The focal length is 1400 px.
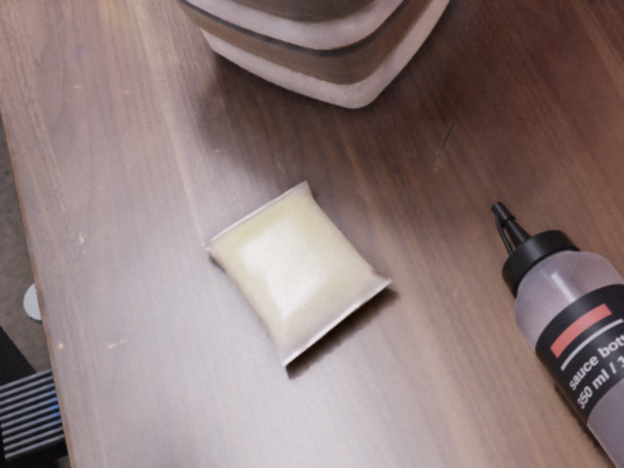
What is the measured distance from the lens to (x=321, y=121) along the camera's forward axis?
915 mm

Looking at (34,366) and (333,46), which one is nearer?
(333,46)

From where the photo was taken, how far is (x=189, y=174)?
912mm

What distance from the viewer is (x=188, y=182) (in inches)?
35.78

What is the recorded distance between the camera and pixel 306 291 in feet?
2.707

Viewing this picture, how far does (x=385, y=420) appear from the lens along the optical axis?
0.794 metres

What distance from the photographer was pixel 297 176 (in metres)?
0.895

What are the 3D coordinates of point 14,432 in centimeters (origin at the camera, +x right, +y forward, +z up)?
(-30.6, 143.9, -20.4)

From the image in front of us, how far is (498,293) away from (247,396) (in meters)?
0.159

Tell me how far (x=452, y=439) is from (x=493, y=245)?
0.419 ft

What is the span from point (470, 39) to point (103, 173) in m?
0.258

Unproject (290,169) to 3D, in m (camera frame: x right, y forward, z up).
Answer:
(-0.014, 0.900, 0.042)

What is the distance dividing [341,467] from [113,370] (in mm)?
157

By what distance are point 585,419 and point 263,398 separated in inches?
7.47

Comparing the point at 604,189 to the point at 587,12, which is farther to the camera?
the point at 587,12

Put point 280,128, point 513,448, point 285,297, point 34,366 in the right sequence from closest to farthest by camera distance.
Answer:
point 513,448 < point 285,297 < point 280,128 < point 34,366

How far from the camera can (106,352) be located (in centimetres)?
85.2

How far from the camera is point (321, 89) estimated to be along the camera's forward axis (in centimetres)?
90.6

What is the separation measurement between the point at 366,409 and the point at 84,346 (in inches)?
7.19

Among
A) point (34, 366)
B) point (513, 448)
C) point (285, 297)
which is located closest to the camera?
point (513, 448)

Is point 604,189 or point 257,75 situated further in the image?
point 257,75

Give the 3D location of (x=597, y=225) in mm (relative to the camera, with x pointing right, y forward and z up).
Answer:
(170, 836, 5)

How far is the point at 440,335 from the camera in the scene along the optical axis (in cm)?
81.6
